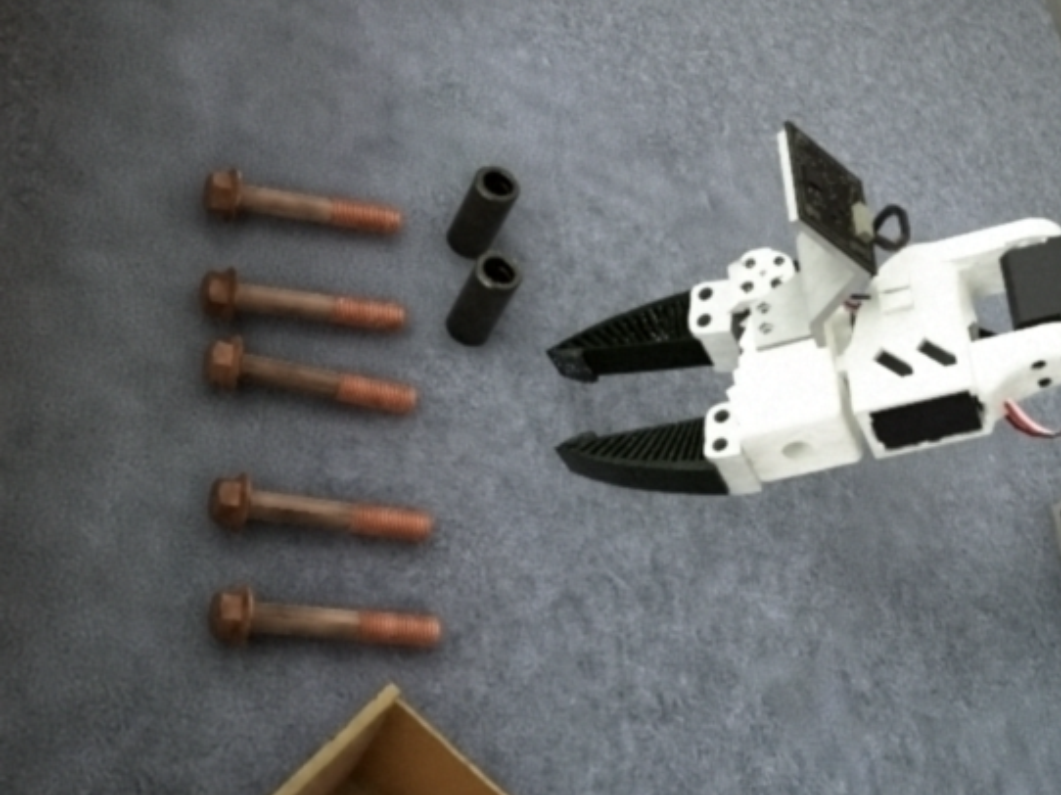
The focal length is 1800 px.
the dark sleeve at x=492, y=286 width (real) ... 18 millimetres
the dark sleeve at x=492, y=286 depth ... 640 millimetres
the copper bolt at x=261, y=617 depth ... 555 millimetres
